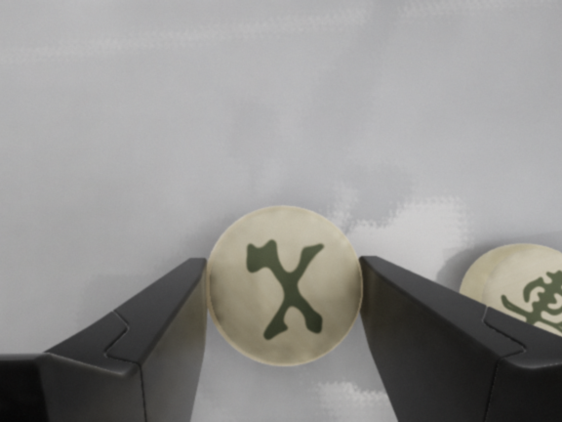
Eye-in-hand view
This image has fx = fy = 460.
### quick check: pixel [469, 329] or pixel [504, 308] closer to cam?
pixel [469, 329]

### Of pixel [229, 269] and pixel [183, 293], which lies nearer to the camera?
pixel [183, 293]

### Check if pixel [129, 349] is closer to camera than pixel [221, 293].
yes

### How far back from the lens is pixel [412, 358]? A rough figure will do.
8 cm

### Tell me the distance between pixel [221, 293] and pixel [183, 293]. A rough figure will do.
2 cm

